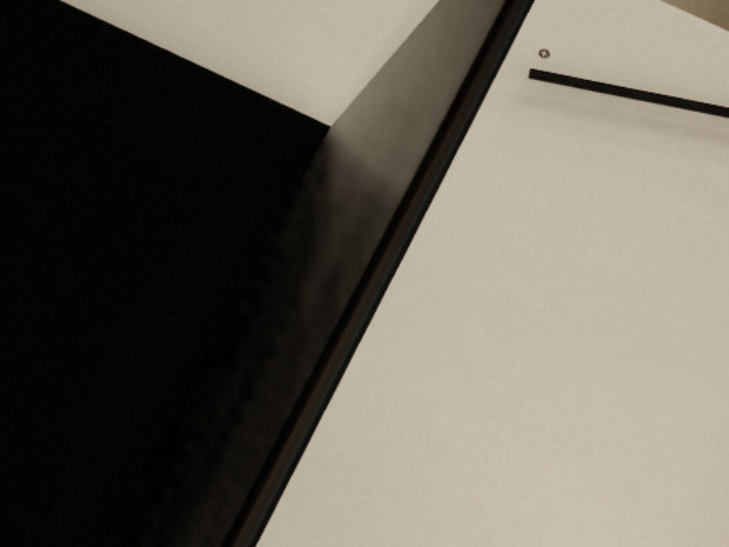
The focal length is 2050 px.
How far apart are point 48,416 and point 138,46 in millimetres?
174

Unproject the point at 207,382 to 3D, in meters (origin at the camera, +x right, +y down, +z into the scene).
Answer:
(-0.056, 0.039, 0.735)

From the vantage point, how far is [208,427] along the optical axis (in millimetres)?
660

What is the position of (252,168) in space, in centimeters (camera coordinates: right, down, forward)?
(-4.6, -4.3, 84.1)

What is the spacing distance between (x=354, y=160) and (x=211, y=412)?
10.4cm

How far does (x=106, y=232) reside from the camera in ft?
2.680

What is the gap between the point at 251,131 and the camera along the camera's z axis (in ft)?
2.787

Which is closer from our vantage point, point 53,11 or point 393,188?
point 393,188

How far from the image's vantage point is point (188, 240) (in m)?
0.821

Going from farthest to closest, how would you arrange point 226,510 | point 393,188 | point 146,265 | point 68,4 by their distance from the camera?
point 68,4 → point 146,265 → point 393,188 → point 226,510

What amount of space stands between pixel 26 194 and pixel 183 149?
0.222 ft

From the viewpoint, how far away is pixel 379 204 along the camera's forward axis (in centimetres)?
59.7

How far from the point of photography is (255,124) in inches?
33.52

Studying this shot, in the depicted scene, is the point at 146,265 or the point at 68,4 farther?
the point at 68,4

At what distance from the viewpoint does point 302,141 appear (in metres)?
0.851

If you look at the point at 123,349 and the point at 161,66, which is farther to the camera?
the point at 161,66

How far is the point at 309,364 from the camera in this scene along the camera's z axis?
54.6cm

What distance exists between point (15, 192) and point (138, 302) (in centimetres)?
6.9

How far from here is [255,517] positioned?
51.3 centimetres

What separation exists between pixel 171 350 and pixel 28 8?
169mm

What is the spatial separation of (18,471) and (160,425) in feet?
0.186

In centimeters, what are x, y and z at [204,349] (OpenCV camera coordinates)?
(-6.3, 3.0, 79.9)

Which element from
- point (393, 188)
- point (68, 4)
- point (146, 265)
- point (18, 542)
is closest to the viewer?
point (393, 188)
